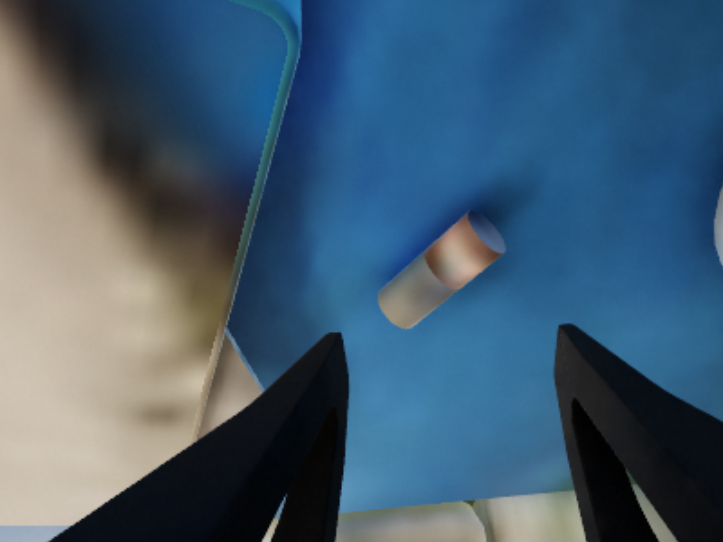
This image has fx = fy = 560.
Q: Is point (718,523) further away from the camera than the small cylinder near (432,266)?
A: no
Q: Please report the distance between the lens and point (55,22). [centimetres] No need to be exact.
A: 8 cm
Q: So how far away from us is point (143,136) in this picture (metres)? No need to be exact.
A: 0.10 m
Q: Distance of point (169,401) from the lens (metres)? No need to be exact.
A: 0.15 m
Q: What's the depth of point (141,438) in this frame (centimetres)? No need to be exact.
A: 16 cm
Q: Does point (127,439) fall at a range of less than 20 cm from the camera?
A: yes
